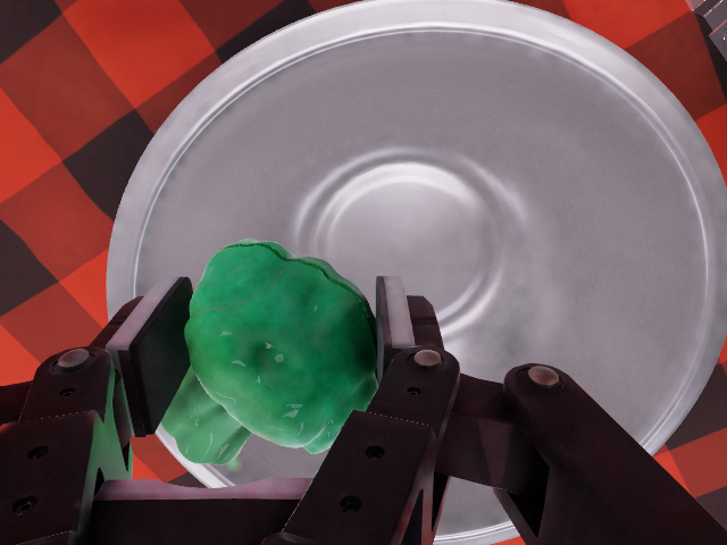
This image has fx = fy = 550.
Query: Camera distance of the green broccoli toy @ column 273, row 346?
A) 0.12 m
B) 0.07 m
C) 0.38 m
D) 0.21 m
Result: A
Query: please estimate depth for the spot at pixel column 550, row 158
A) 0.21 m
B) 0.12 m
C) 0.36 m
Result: A
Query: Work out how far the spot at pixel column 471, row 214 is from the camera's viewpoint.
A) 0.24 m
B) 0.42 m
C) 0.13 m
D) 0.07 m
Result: A
